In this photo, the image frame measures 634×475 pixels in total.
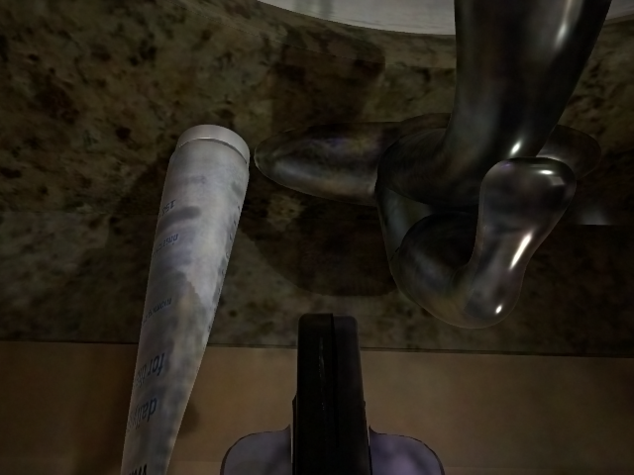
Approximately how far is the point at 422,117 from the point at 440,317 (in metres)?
0.10

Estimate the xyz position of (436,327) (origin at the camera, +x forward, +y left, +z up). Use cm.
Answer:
(27.8, -5.9, -4.4)

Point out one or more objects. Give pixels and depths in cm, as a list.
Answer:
- white tube (191, 247): 21.5 cm

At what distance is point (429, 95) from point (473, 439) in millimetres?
152

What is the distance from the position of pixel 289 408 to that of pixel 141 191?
0.457ft

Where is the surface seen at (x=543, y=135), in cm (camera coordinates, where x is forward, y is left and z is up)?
(16.6, -6.6, 3.0)

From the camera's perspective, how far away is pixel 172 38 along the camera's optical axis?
22.9 centimetres

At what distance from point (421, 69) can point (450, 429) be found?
0.16m

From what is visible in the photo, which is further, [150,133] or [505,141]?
[150,133]

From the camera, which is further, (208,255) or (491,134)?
(208,255)

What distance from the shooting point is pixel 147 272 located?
296 mm

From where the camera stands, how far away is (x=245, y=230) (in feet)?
1.03

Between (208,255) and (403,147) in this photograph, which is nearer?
(208,255)

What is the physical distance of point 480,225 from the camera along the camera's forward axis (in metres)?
0.15

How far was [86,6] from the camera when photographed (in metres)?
0.22

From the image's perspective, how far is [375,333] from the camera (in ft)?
0.90

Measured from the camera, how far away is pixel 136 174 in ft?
0.96

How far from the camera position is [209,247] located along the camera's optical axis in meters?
0.22
